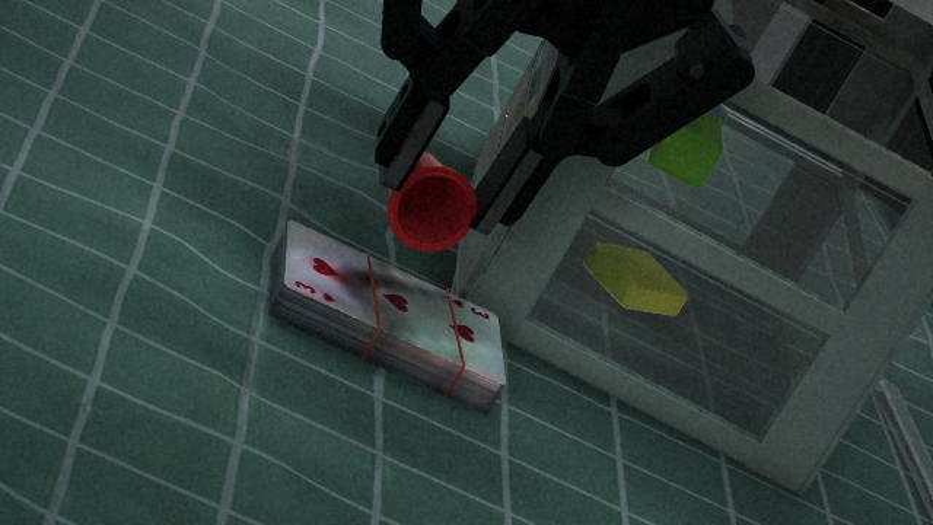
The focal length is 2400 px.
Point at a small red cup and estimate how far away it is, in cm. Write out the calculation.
Position in the image: (424, 219)
Opposite edges: (399, 239), (463, 175)
Size in pixels = √((463 − 399)² + (239 − 175)²) = 91 px
Real size ≈ 3.0 cm
Depth = focal length × real size ÷ size in pixels = 2400 × 3.0 ÷ 91 = 79.1 cm
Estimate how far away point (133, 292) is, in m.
0.765
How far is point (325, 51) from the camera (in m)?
1.068
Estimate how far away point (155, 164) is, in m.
0.862
